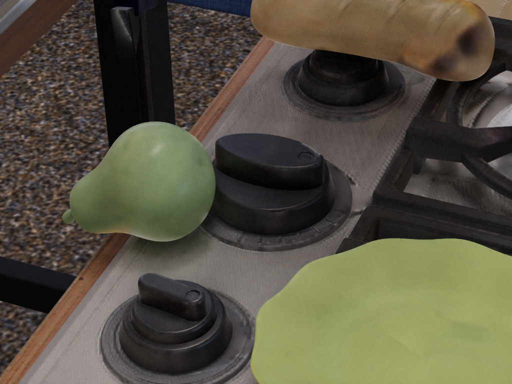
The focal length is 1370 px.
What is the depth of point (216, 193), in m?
0.480
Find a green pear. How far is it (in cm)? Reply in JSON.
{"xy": [144, 167], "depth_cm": 44.9}
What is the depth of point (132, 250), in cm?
47.3
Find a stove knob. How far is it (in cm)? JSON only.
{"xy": [261, 188], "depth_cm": 48.0}
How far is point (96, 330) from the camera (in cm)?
44.2
